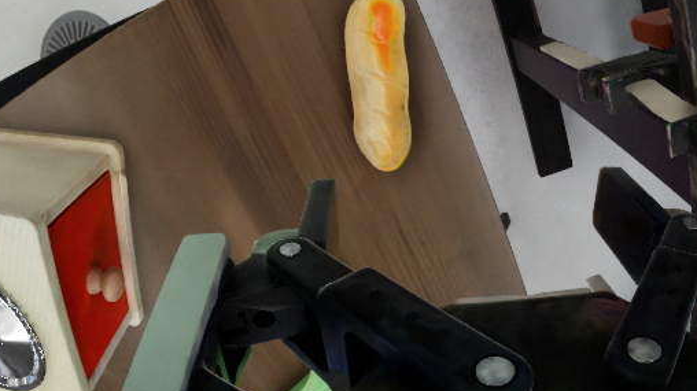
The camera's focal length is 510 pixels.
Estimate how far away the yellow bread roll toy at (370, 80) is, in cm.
27.7
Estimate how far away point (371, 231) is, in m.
0.326
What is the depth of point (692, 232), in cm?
10.9
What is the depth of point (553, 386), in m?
0.074
